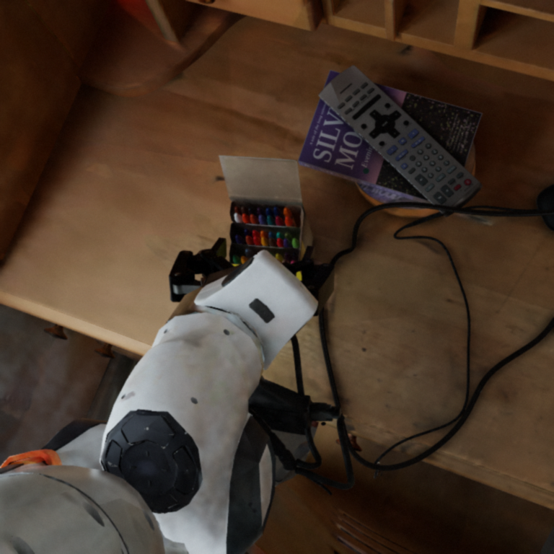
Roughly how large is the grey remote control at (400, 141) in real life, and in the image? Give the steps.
Physical size ≈ 19.0 cm
Opposite edges: (333, 78), (467, 203)
Apparent size = sqrt((467 - 333)^2 + (203 - 78)^2) = 183 px
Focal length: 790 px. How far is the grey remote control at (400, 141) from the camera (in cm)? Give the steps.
Depth = focal length * physical size / apparent size = 790 * 19.0 / 183 = 82.0 cm
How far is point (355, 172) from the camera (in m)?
0.812
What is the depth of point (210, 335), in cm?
57.2
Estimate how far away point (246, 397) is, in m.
0.562
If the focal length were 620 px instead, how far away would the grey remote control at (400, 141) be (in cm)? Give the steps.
Depth = focal length * physical size / apparent size = 620 * 19.0 / 183 = 64.4 cm
